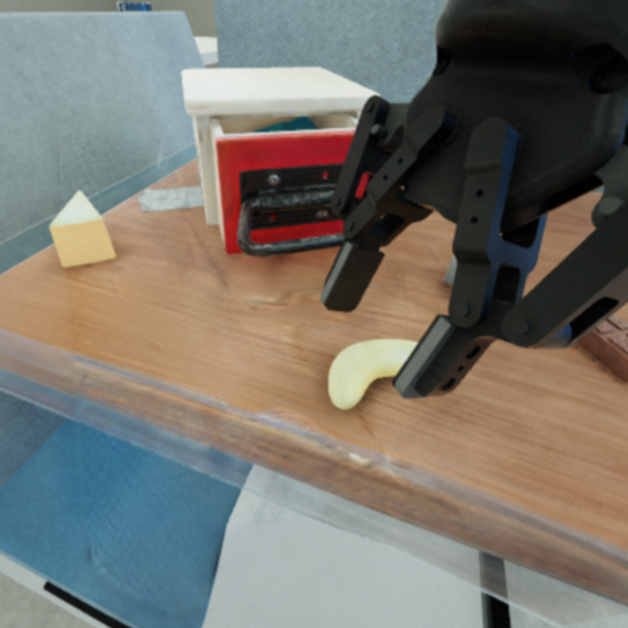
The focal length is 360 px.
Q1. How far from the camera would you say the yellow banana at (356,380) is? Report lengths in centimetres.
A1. About 17.4cm

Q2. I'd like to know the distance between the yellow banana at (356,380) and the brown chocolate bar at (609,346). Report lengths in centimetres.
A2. About 14.9cm

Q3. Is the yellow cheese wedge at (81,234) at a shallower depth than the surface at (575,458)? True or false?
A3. False

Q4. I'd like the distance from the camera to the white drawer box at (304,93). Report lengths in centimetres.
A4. About 25.7cm

